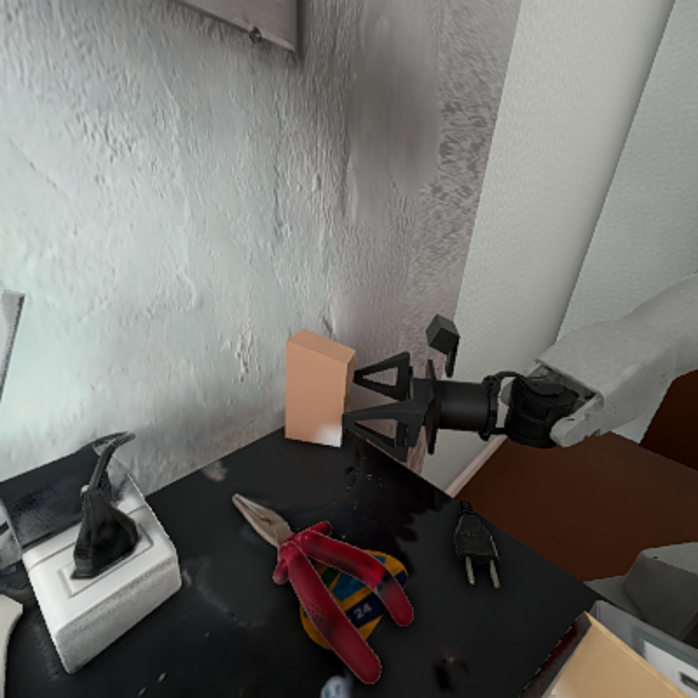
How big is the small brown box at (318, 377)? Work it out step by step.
True span ~ 12.2 cm
Endpoints: (312, 442), (322, 336)
Apparent span = sqrt((322 - 312)**2 + (442 - 336)**2) = 106 px
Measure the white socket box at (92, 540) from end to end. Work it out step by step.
True span ~ 12.2 cm
Endpoints: (59, 457), (128, 629)
Apparent span = sqrt((128 - 59)**2 + (629 - 457)**2) = 185 px
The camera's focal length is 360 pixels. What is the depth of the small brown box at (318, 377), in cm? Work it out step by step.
Distance from the camera = focal length * true span / apparent span = 360 * 12.2 / 106 = 41.4 cm
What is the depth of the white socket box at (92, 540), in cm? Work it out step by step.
Distance from the camera = focal length * true span / apparent span = 360 * 12.2 / 185 = 23.7 cm
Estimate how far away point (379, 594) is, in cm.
25.6
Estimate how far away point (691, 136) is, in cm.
137.4
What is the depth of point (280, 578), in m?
0.259
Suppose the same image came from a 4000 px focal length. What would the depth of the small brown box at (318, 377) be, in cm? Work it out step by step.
Distance from the camera = focal length * true span / apparent span = 4000 * 12.2 / 106 = 460.4 cm
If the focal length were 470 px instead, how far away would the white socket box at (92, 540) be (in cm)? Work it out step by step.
Distance from the camera = focal length * true span / apparent span = 470 * 12.2 / 185 = 31.0 cm
